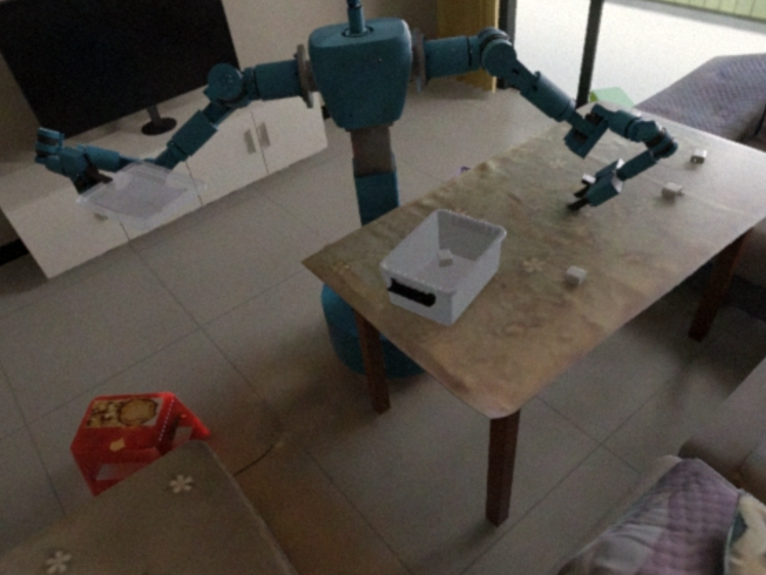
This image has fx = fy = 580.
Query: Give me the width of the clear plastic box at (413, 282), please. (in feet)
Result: 1.0ft.
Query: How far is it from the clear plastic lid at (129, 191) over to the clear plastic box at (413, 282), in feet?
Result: 2.7ft.
